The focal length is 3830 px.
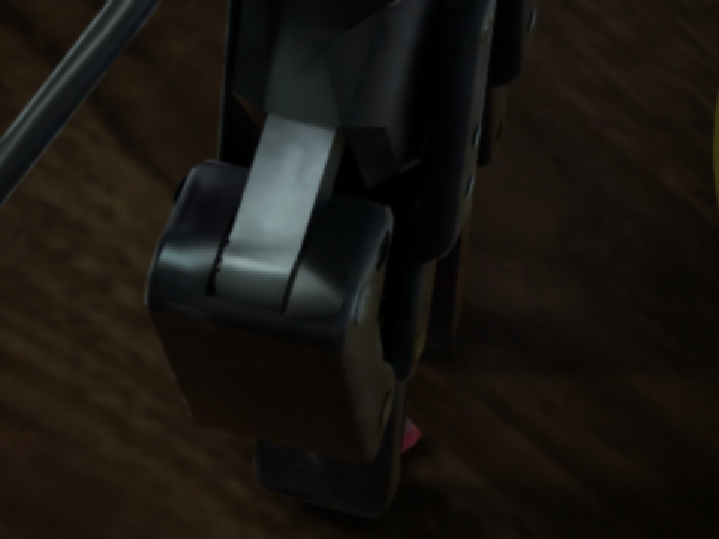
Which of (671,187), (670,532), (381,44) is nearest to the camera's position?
(381,44)

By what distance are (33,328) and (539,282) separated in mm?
83

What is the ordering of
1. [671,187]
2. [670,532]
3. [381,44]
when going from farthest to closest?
[671,187]
[670,532]
[381,44]

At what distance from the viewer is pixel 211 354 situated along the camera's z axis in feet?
1.637

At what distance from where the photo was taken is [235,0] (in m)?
0.514

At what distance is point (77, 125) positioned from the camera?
25.39 inches

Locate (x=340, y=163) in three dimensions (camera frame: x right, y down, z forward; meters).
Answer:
(-0.003, -0.014, 0.519)

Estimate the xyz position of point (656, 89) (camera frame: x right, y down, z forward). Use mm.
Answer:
(51, -31, 655)

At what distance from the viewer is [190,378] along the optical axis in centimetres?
51.3

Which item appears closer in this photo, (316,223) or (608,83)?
(316,223)

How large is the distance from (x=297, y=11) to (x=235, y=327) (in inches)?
1.61

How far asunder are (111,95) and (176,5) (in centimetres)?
2.4

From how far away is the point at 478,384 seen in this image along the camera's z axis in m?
0.610

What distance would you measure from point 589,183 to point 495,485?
0.220 feet

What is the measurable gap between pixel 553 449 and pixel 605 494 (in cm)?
1.2

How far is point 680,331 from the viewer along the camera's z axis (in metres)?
0.619

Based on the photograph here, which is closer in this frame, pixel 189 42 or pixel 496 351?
pixel 496 351

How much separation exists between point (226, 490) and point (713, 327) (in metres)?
0.086

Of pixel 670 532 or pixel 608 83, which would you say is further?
pixel 608 83

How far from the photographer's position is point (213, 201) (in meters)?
0.491

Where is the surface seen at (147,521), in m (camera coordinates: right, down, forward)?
(-0.033, 0.039, 0.589)

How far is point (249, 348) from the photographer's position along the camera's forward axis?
1.613 ft

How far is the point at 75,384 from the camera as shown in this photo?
60.7 centimetres
